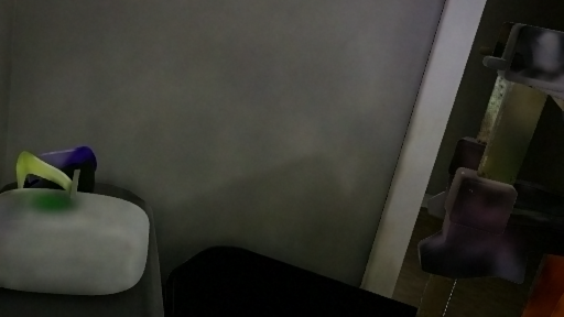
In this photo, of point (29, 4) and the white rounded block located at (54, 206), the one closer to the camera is the white rounded block located at (54, 206).
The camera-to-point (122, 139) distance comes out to 817 mm.
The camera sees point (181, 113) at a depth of 816 mm.
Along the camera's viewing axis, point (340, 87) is 834 mm out.
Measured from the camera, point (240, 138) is 840 mm away.
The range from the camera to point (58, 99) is 786 mm.
